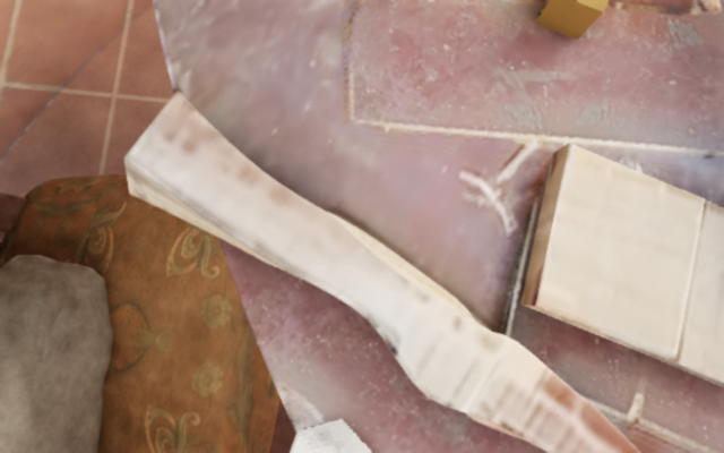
Estimate depth: the curved furniture leg at 488,372. Write numbers in words.
Two hundred twenty-three millimetres
The spot at 92,394 vs the spot at 454,25: is the first one farther from the camera?
Yep
When you look at this picture and think about how far things are from the camera, which would you say is nearer, the short wooden slat at 648,296 or the spot at 82,0?
The short wooden slat at 648,296
Guess how far the spot at 316,201 is from the lens. Write numbers in words.
Two hundred sixty-seven millimetres
Is the camera closer to the spot at 129,171 than to the spot at 256,69?
Yep
If you stretched a string from the spot at 129,171 straight to the curved furniture leg at 488,372, how long would it be? Write numbers in words.
Two hundred twenty millimetres
What's the camera's distance to the spot at 585,284? Write numbers in words.
Two hundred forty-two millimetres
